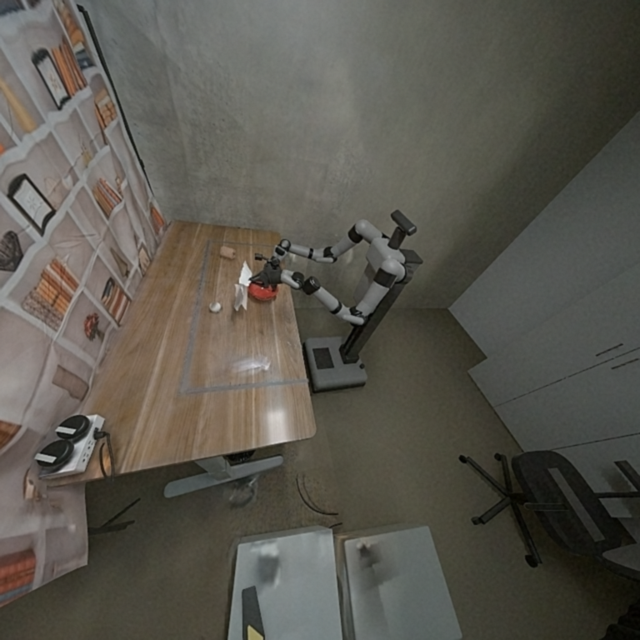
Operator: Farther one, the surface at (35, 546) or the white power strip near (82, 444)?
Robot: the white power strip near (82, 444)
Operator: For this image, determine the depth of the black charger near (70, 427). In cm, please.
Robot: 56.3 cm
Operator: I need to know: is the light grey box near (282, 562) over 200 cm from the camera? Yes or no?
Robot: no
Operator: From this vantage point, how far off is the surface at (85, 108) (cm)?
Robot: 73.4 cm
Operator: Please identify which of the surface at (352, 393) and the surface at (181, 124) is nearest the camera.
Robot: the surface at (181, 124)
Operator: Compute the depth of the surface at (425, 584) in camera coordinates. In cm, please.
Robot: 99.5 cm
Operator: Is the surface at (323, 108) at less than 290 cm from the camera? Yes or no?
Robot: yes
